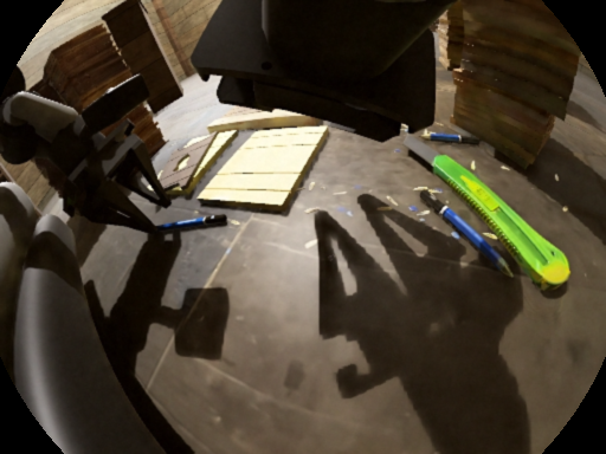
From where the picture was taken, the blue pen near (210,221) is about 8.2 in away.
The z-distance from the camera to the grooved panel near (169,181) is 10.7 in.
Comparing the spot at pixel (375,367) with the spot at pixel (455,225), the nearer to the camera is the spot at pixel (375,367).
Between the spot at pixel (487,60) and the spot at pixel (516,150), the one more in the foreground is the spot at pixel (487,60).
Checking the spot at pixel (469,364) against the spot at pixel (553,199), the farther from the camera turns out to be the spot at pixel (553,199).
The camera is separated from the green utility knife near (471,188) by 5.8 in.
